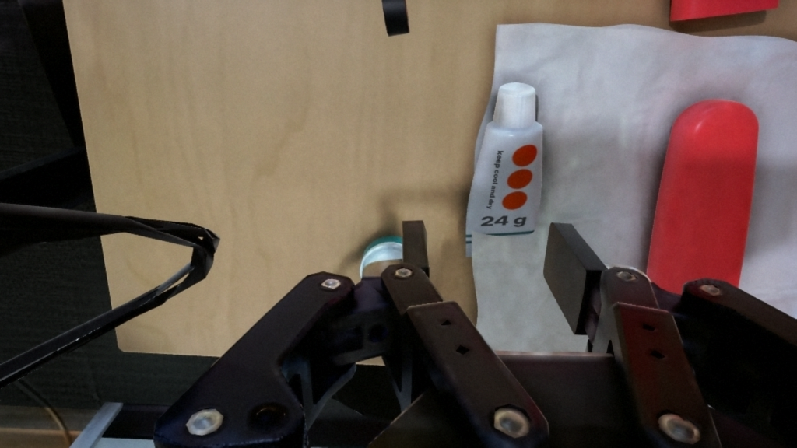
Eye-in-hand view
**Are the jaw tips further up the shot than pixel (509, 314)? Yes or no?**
Yes.

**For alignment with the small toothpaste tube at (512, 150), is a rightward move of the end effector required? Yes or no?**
Yes

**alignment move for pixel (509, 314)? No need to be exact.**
3 cm to the right and 8 cm down to line up with pixel (509, 314).

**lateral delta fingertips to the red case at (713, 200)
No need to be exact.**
It comes to 12 cm to the right.

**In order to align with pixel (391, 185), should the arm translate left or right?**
It's left for pixel (391, 185).

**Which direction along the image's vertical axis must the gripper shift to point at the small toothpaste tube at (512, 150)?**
Looks like up.

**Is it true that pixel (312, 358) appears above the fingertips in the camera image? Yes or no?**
No.

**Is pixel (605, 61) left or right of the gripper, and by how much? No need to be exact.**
Maybe 6 cm to the right.

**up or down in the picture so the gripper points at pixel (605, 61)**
Move up in the image.

